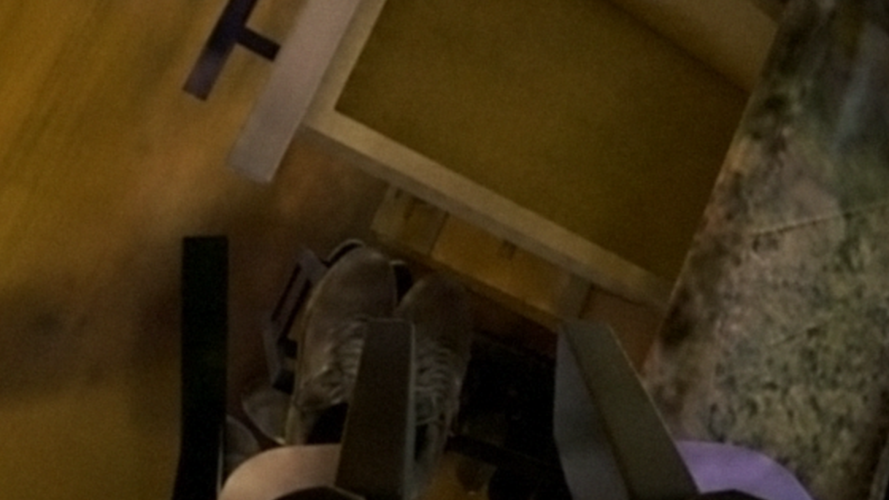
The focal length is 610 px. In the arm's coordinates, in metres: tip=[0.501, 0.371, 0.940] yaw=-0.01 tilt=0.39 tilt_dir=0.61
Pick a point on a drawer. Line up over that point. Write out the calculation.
Drawer: pixel (442, 27)
Spot straight below the gripper: (256, 184)
Error right in the picture ~ 0.079 m
Error up in the picture ~ 0.114 m
Picture right, in the arm's axes = (cos(yaw), sin(yaw)) = (cos(-0.01), sin(-0.01)) = (1.000, -0.010)
Picture up, in the arm's axes = (-sin(yaw), cos(yaw)) = (0.010, 1.000)
Move = error right * picture right + error up * picture up = 0.079 * (1.000, -0.010) + 0.114 * (0.010, 1.000) = (0.080, 0.113) m
Target = tip + move = (0.501, 0.371) + (0.080, 0.113) = (0.581, 0.484) m
Length of the move = sqrt(0.080**2 + 0.113**2) = 0.138 m
Lined up already (within 0.02 m)? 0.138 >= 0.02, so no
